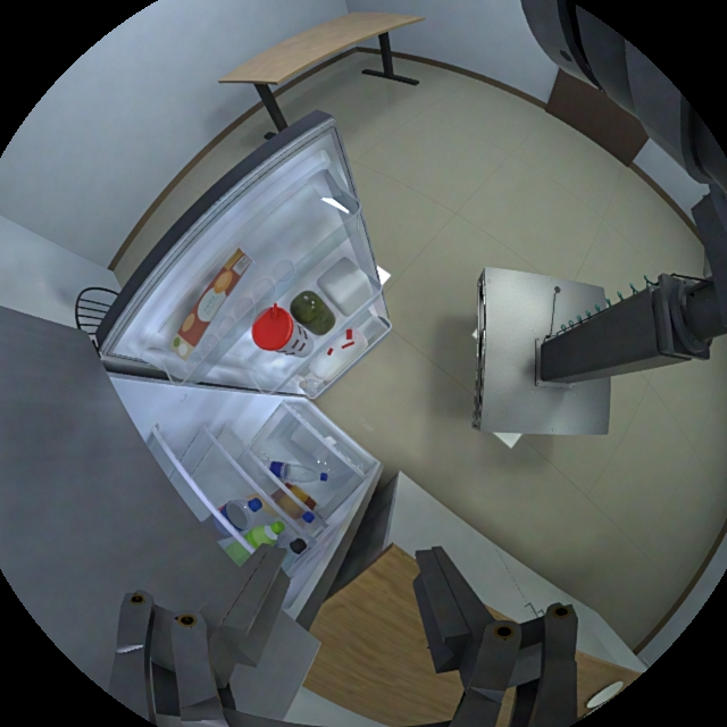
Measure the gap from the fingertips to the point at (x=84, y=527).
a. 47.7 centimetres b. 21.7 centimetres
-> b
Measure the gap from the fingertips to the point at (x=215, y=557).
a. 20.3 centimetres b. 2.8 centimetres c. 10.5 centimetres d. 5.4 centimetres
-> a
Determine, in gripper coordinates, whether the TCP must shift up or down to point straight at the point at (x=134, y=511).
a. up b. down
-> b
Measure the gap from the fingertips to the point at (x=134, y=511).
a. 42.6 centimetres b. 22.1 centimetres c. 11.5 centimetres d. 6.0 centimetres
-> b
